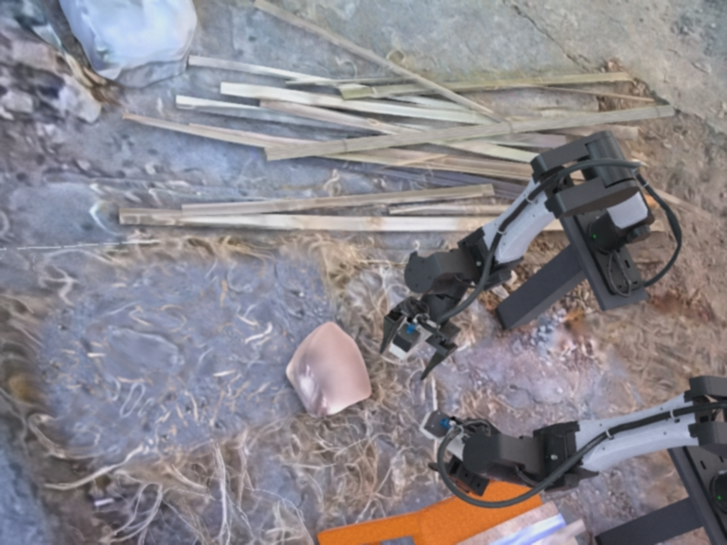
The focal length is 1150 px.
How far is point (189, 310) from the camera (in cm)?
198.5
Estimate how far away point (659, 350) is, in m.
2.293
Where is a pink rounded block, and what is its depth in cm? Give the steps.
Position in the image: (339, 368)
Edge pixels: (309, 334), (345, 407)
Size in pixels = sqrt((345 - 309)^2 + (407 - 334)^2) = 81 px
Physical size: about 14.6 cm
Distance = focal length * physical size / size in pixels = 1150 * 14.6 / 81 = 207.3 cm
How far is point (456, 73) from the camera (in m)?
2.399
